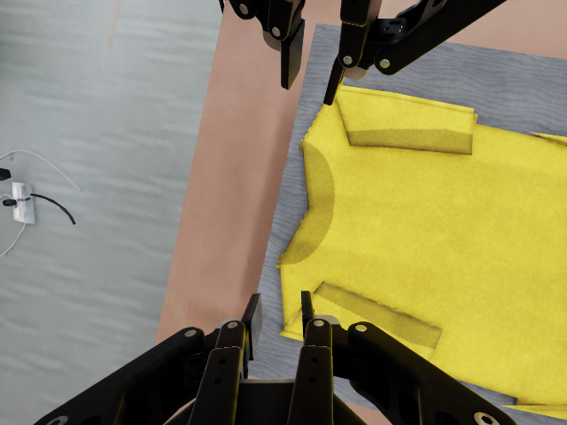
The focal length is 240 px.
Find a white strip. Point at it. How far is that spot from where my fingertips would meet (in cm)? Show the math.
Where the fingertips would meet: pixel (281, 306), depth ≈ 15.9 cm
White strip: pixel (25, 208), depth ≈ 111.3 cm
Forward = object depth - fingertip depth = 111.3 - 15.9 = 95.4 cm
Right of the fingertips ≈ -122.0 cm
Down from the fingertips ≈ -8.2 cm
Distance = √(forward² + right² + down²) = √(95.4² + (-122.0)² + (-8.2)²) = 155.1 cm
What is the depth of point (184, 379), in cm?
10.5
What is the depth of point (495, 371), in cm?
20.7
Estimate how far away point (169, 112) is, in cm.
113.6
